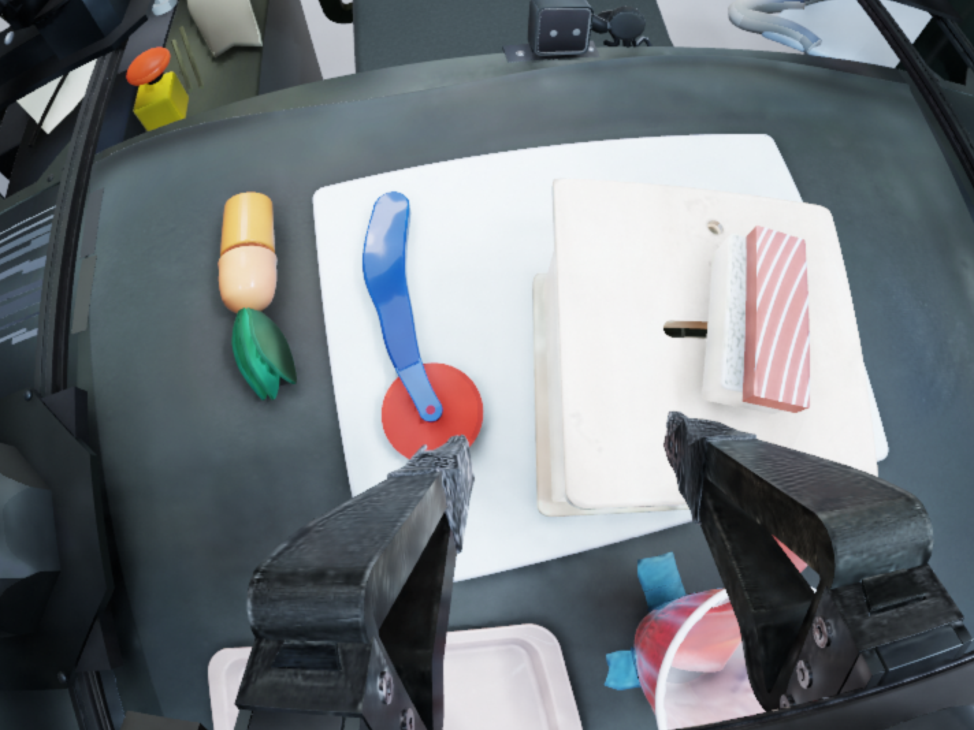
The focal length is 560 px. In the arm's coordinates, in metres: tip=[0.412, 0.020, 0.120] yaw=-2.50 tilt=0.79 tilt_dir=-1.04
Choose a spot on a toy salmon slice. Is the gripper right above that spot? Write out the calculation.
Toy salmon slice: at (774, 280)
Spot straight below the gripper: (523, 487)
Gap right in the image ≈ 0.097 m
Gap up in the image ≈ 0.061 m
Image right, in the arm's axes = (cos(yaw), sin(yaw)) = (cos(-2.50), sin(-2.50)) = (-0.801, -0.598)
Image up, in the arm's axes = (-sin(yaw), cos(yaw)) = (0.598, -0.801)
Move = gap right * image right + gap up * image up = 0.097 * (-0.801, -0.598) + 0.061 * (0.598, -0.801) = (-0.041, -0.107) m
New position = tip + move = (0.412, 0.020) + (-0.041, -0.107) = (0.371, -0.087) m
Distance to move = sqrt((-0.041)^2 + (-0.107)^2) = 0.115 m
Lined up (within 0.02 m)? 0.115 >= 0.02, so no
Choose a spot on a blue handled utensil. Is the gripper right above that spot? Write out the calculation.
Blue handled utensil: at (439, 401)
Spot straight below the gripper: (523, 487)
Gap right in the image ≈ -0.044 m
Gap up in the image ≈ 0.052 m
Image right, in the arm's axes = (cos(yaw), sin(yaw)) = (cos(-2.50), sin(-2.50)) = (-0.801, -0.598)
Image up, in the arm's axes = (-sin(yaw), cos(yaw)) = (0.598, -0.801)
Move = gap right * image right + gap up * image up = -0.044 * (-0.801, -0.598) + 0.052 * (0.598, -0.801) = (0.066, -0.015) m
New position = tip + move = (0.412, 0.020) + (0.066, -0.015) = (0.478, 0.005) m
Distance to move = sqrt(0.066^2 + (-0.015)^2) = 0.068 m
Lined up (within 0.02 m)? 0.068 >= 0.02, so no
